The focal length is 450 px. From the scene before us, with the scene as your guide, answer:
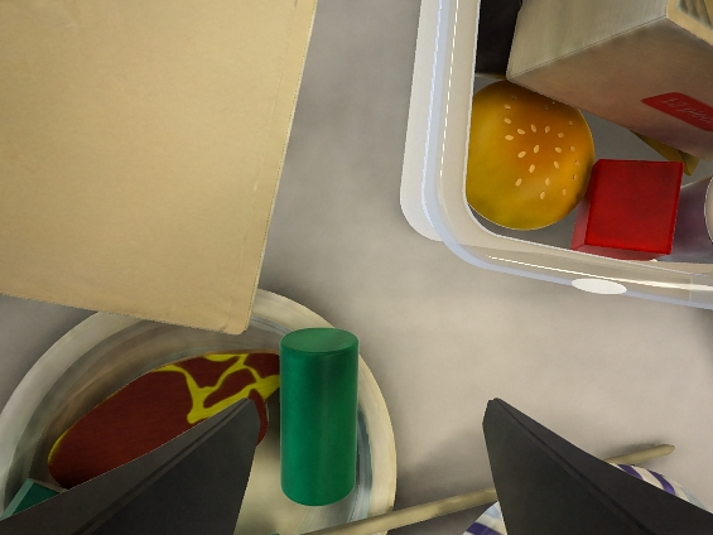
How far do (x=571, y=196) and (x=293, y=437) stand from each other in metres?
0.16

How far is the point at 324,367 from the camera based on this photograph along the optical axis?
0.16 metres

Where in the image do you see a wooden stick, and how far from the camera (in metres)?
[352,528], 0.173 metres

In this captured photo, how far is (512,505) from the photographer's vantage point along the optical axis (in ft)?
0.30

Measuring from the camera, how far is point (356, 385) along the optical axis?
0.17 meters

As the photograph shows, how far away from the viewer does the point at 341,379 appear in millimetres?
160

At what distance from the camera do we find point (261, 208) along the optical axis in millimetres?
70

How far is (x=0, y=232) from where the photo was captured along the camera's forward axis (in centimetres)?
6.6

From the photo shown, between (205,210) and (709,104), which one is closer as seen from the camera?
(205,210)

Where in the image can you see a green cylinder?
(335, 353)

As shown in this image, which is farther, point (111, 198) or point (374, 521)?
point (374, 521)

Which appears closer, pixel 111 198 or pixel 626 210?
pixel 111 198

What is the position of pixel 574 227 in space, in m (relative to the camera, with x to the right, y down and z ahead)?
(0.106, -0.019, 0.213)

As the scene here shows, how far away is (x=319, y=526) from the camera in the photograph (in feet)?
0.62

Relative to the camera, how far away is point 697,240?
183 mm

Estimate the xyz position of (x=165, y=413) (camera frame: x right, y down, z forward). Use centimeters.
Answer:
(-7.3, 5.6, 17.7)

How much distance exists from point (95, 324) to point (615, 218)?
21.5 cm

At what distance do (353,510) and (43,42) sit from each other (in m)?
0.18

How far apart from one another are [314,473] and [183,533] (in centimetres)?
9.5
